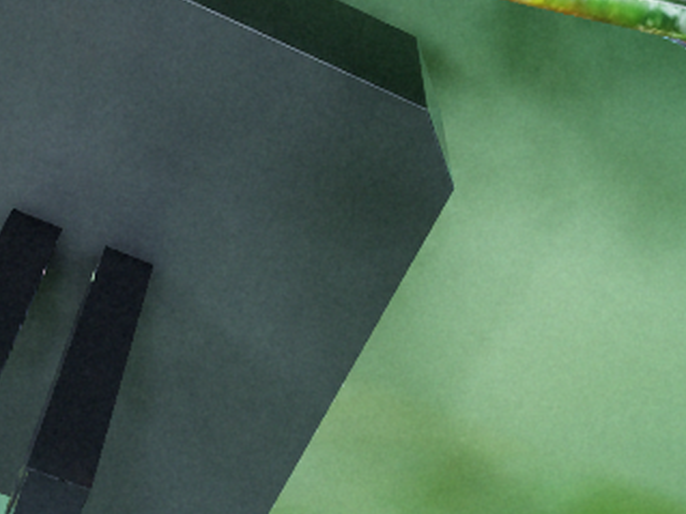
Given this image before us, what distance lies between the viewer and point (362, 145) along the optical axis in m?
1.168

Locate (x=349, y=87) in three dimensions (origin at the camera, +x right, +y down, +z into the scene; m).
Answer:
(0.006, -0.156, 1.141)

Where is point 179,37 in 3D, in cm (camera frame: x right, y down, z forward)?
(-14.6, -19.6, 111.9)

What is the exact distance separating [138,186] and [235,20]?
190 millimetres

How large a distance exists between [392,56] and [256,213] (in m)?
0.208

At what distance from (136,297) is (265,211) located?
0.149 meters

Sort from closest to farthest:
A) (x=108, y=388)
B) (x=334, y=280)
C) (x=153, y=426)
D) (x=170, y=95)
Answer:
(x=108, y=388), (x=170, y=95), (x=334, y=280), (x=153, y=426)

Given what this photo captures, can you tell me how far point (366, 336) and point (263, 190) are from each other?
19.3 centimetres

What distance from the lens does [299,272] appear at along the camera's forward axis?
1.232 metres

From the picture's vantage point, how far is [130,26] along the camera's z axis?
1.115 meters

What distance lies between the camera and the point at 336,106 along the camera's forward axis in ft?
3.772

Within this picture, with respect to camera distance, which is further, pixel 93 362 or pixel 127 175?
pixel 127 175

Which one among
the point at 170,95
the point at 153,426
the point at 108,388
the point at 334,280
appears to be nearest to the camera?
the point at 108,388

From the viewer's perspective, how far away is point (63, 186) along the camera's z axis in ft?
3.899

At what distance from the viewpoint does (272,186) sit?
1.188 metres

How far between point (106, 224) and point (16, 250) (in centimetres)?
10.0

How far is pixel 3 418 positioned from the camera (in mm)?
1316

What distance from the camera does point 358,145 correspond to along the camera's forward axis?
3.832 feet

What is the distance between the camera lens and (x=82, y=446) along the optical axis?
95.6 cm

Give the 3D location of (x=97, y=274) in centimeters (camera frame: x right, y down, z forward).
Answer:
(-23.1, 1.6, 116.9)

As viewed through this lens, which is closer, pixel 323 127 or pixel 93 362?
pixel 93 362

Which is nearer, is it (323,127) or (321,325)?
(323,127)

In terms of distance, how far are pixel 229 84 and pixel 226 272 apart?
0.196 metres
